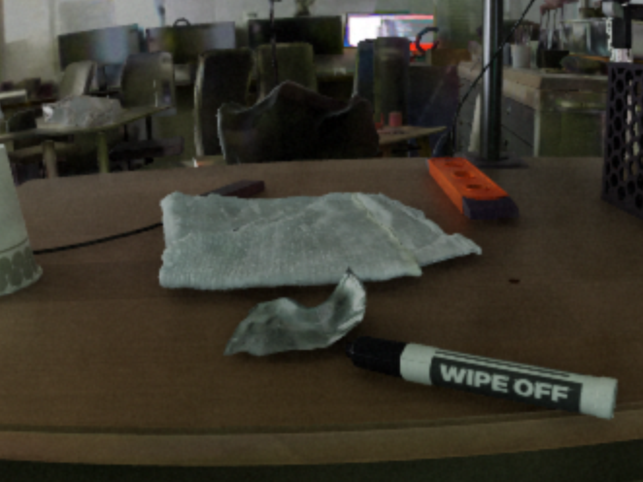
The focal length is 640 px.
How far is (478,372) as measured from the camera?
256mm

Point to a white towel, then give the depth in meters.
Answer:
[199,240], 0.417 meters

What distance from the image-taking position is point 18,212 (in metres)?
0.427

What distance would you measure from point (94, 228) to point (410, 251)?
11.99 inches

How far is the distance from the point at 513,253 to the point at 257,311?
19.7cm

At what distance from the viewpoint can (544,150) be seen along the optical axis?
136.3 cm

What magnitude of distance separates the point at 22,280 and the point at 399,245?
26.9 cm

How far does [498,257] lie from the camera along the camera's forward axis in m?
0.434

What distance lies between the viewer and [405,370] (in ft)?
0.893

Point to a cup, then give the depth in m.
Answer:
(2, 255), 0.411 m

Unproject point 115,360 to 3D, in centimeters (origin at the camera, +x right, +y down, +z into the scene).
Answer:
(-10.6, 5.9, 31.5)

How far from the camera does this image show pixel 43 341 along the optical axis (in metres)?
0.340

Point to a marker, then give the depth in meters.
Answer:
(453, 366), 0.262 meters

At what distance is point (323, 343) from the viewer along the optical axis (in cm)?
31.2

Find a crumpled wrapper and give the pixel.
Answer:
(269, 335)

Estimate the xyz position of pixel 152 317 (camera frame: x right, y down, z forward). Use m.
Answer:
(-0.099, 0.043, 0.365)

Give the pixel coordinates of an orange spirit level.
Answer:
[471,187]

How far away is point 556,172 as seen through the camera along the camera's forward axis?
71.4cm
